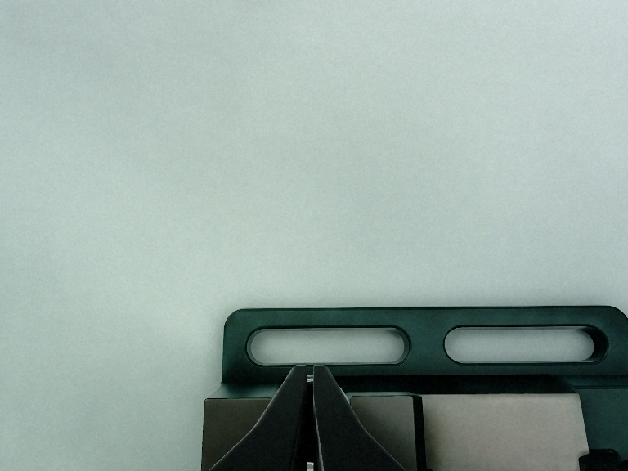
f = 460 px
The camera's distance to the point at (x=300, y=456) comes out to 83 millimeters.
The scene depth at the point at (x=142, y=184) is 194 millimeters.
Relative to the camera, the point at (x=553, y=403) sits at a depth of 147 millimeters.
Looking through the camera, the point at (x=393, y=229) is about 188 millimeters away.
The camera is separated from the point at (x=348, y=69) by 207 millimeters.
